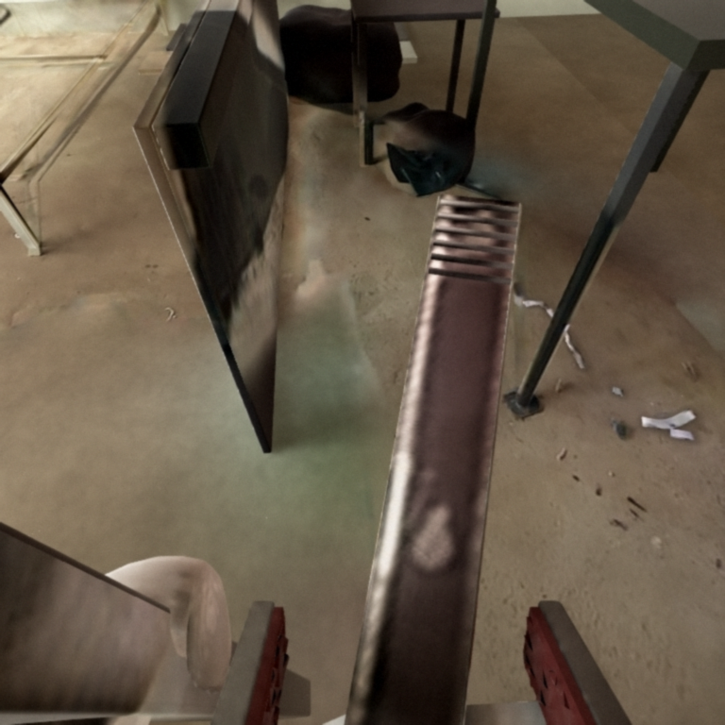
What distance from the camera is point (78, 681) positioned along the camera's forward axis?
81 mm

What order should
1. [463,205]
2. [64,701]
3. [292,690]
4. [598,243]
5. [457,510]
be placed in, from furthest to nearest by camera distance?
1. [598,243]
2. [292,690]
3. [463,205]
4. [457,510]
5. [64,701]

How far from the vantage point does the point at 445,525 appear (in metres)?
0.104

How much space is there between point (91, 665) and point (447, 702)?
71 millimetres

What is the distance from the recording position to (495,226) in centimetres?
12.7

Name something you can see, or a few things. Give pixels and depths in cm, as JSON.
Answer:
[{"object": "white offcut", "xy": [688, 415], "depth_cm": 107.2}, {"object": "metal spring clamp", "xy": [402, 597], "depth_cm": 10.0}]

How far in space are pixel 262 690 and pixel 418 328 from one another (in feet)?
0.284

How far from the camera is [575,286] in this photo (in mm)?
798

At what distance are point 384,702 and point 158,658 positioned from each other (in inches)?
2.28

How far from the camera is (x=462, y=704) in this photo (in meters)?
0.092

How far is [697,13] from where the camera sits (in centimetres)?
55.1

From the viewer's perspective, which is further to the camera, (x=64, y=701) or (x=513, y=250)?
(x=513, y=250)

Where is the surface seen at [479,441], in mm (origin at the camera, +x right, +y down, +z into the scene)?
(29, 19, 109)

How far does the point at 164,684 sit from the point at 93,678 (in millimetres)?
35

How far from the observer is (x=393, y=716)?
9.3 cm

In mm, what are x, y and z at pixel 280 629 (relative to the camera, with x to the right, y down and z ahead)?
(-18, 59, 99)

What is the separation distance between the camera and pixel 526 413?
107.9cm
